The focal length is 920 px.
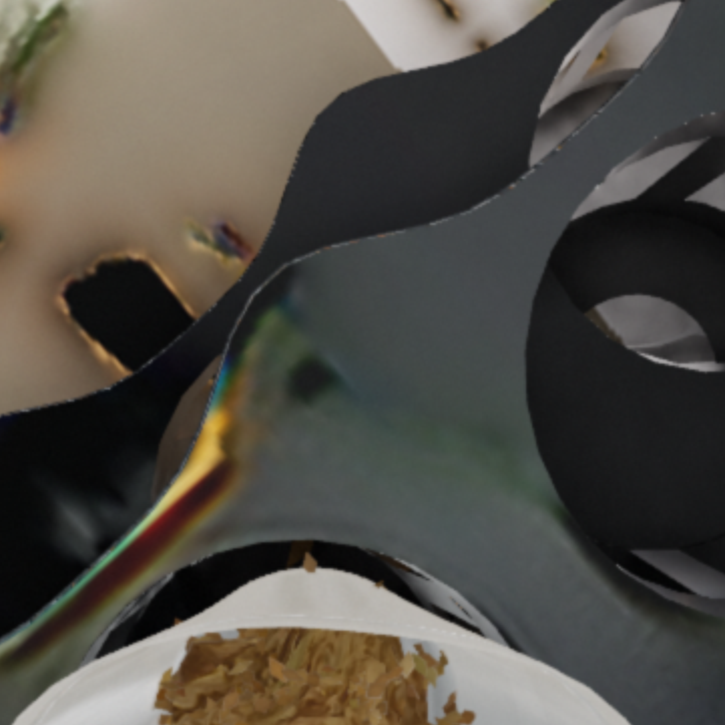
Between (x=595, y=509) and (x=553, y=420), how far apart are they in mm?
18

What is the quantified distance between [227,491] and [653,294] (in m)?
0.099

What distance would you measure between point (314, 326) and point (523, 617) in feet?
0.163

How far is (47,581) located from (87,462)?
23mm

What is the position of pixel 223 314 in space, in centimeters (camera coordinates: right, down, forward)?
(-2.5, -0.8, 16.5)

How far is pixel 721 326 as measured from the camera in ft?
0.605

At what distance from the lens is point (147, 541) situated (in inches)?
4.81

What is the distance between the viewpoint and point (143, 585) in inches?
4.80

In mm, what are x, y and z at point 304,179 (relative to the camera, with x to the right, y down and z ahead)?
(-11, -32, 167)

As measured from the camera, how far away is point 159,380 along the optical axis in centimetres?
16.4

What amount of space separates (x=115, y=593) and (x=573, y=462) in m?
0.089

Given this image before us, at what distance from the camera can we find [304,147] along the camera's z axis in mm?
167

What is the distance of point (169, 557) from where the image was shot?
12.2 cm

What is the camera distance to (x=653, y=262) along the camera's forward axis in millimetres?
183

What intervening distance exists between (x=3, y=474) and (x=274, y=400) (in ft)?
0.217

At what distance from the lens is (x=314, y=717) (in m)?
0.135

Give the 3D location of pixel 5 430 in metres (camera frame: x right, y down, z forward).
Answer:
(-0.065, 0.012, 0.161)

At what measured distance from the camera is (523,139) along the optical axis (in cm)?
17.1
